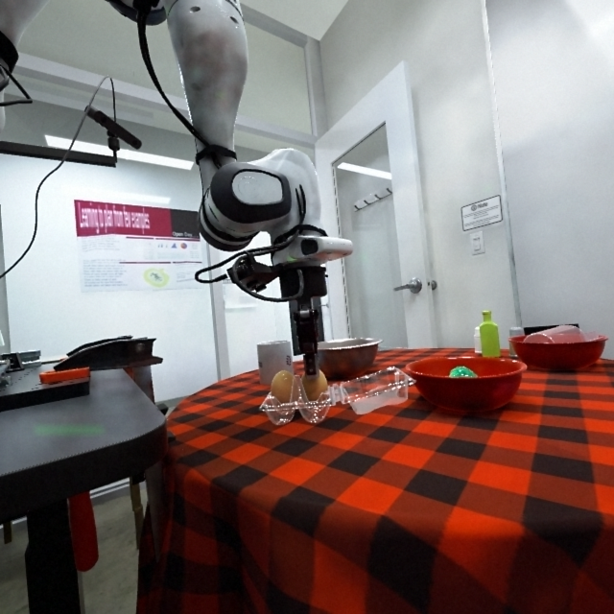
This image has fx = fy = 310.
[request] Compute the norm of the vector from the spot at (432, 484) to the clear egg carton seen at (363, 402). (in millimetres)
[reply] 163
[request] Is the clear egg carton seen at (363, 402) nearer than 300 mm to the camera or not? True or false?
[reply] False.
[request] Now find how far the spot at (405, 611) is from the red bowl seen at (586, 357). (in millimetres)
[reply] 591
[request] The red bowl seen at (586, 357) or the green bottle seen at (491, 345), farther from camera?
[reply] green bottle
